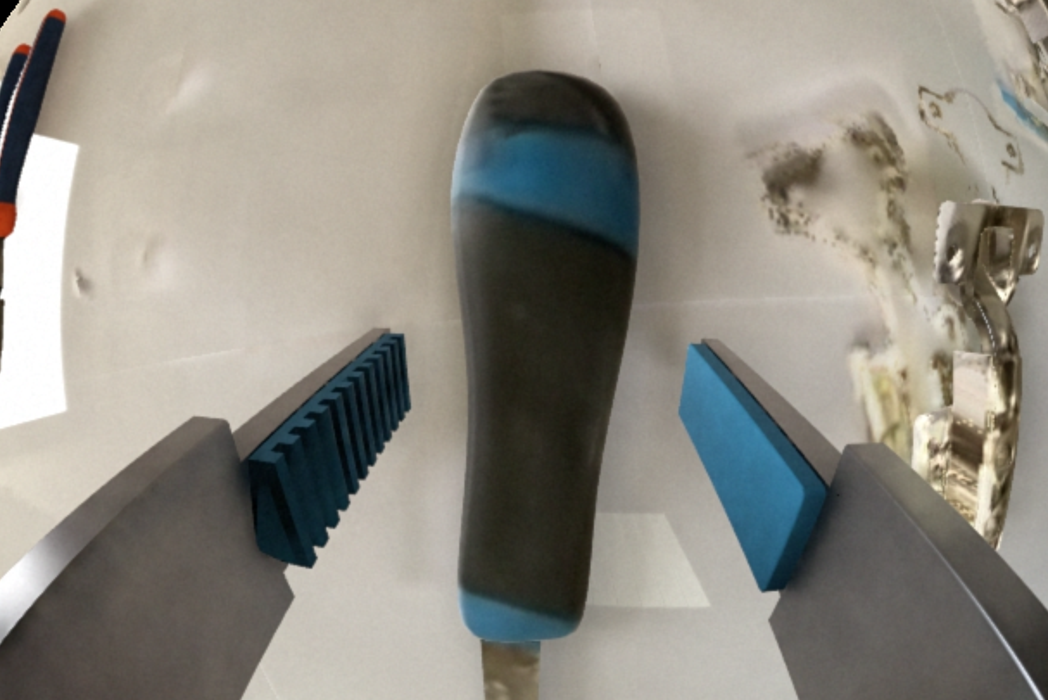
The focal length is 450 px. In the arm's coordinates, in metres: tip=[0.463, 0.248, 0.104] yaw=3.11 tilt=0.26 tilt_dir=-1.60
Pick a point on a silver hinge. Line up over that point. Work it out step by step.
Silver hinge: pixel (969, 254)
Spot straight below the gripper: (544, 370)
Gap right in the picture ≈ 0.113 m
Gap up in the picture ≈ 0.038 m
Picture right, in the arm's axes = (cos(yaw), sin(yaw)) = (cos(3.11), sin(3.11)) = (-1.000, 0.032)
Picture up, in the arm's axes = (-sin(yaw), cos(yaw)) = (-0.032, -1.000)
Move = gap right * picture right + gap up * picture up = 0.113 * (-1.000, 0.032) + 0.038 * (-0.032, -1.000) = (-0.114, -0.034) m
Goal = tip + move = (0.463, 0.248) + (-0.114, -0.034) = (0.349, 0.214) m
Distance to move = sqrt((-0.114)^2 + (-0.034)^2) = 0.119 m
Already lined up (within 0.02 m)? 0.119 >= 0.02, so no
